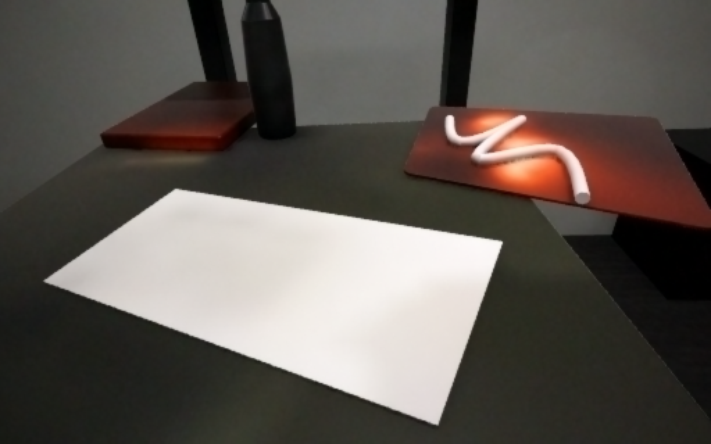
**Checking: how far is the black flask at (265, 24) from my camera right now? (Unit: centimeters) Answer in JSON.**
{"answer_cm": 38.1}

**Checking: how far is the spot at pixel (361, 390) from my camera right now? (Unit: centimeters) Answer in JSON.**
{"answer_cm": 16.8}

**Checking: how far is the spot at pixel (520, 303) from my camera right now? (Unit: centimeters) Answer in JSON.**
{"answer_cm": 21.1}

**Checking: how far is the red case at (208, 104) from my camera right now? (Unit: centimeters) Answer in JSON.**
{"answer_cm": 51.2}

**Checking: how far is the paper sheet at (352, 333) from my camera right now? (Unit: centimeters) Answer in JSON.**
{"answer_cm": 19.5}

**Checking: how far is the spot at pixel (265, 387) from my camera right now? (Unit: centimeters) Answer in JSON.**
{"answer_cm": 17.4}

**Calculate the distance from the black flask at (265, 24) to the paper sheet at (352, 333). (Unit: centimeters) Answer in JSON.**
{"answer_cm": 32.1}

